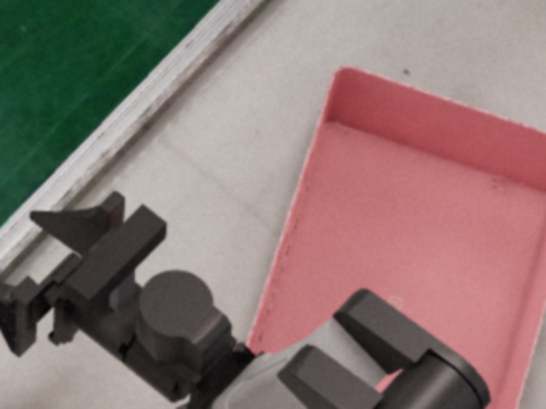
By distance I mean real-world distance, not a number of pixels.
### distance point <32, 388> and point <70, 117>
0.26 m

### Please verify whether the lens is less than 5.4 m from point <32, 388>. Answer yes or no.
Yes

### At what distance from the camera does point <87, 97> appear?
3.08 m

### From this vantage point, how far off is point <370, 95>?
3.27 m

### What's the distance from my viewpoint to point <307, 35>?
3.36 m

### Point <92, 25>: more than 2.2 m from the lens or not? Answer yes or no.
Yes

